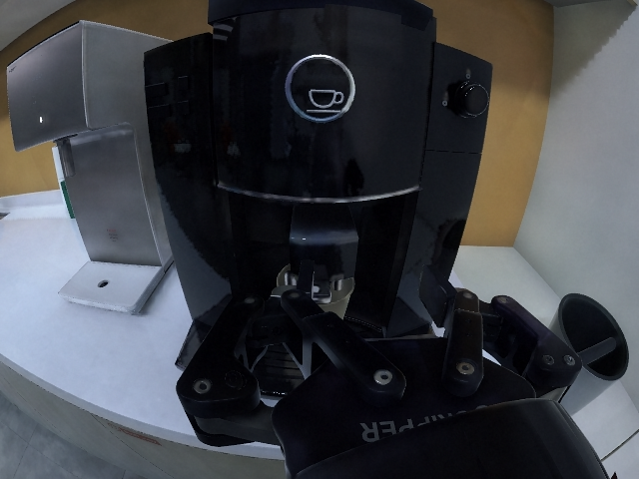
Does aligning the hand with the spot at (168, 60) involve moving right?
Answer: Nope.
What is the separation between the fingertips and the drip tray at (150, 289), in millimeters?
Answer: About 350mm.
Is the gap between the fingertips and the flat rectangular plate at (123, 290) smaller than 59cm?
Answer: Yep.
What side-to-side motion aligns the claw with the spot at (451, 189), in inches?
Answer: Right 3.1in.
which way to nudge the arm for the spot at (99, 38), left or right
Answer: Left.
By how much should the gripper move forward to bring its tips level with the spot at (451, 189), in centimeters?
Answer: About 5.5cm.
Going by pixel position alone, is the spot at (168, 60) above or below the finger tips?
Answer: Above.
